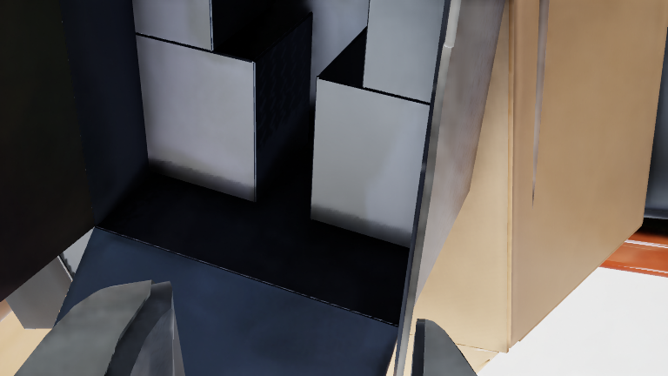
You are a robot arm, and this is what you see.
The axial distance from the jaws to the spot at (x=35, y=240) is 5.9 cm.
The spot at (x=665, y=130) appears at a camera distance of 32.2 cm.
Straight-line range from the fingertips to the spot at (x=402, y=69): 8.2 cm.
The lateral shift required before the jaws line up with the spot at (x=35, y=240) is 7.3 cm left.
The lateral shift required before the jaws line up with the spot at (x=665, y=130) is 14.3 cm right.
